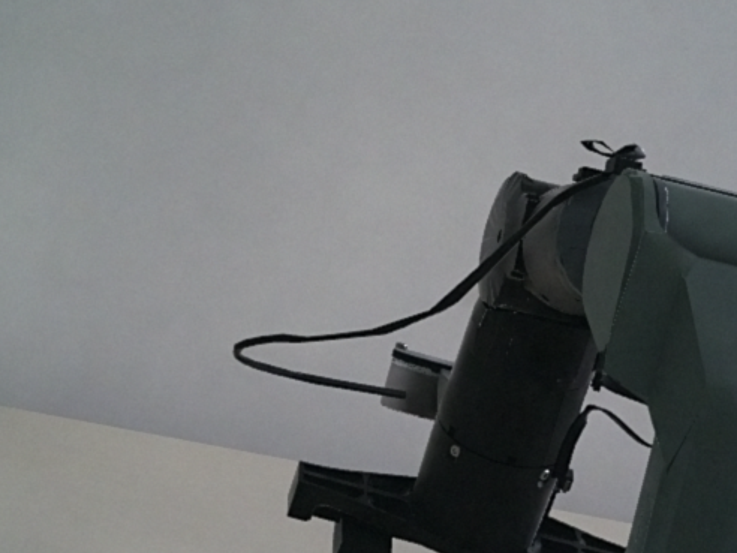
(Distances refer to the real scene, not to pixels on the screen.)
As the crow flies, the spot at 111,523 to the spot at 568,286 is 0.48 m.
Along the camera's viewing axis, the spot at 146,505 is 2.92 m out.
The distance from the camera to the spot at 568,286 is 2.48 m.
The distance from the camera to the spot at 487,370 is 2.57 m.
Of the spot at 691,525 and the spot at 111,523, the lower depth value goes to the spot at 691,525.
